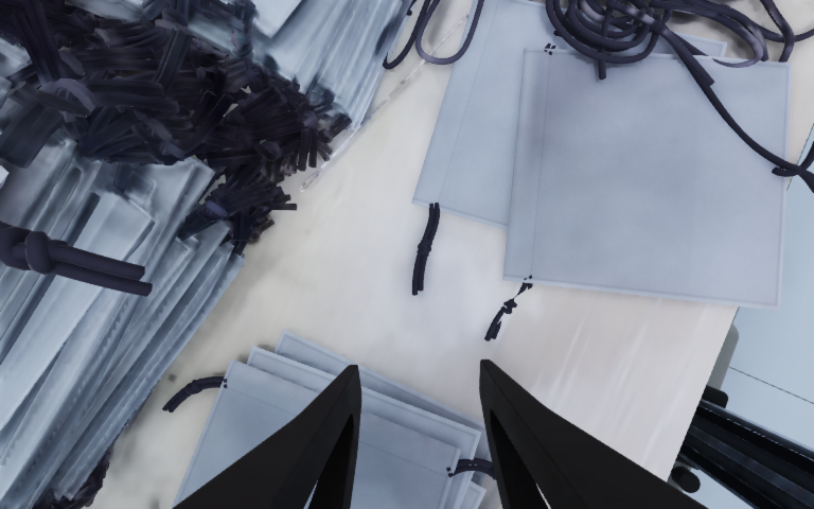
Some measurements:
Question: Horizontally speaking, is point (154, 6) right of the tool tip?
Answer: No.

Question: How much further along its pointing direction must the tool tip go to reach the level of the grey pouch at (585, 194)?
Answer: 12.8 centimetres.

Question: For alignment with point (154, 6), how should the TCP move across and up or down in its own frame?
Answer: Left: 11.9 centimetres; up: 12.6 centimetres.

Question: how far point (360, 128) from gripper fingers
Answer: 18.3 centimetres.

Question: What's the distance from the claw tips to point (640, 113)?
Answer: 22.5 centimetres.

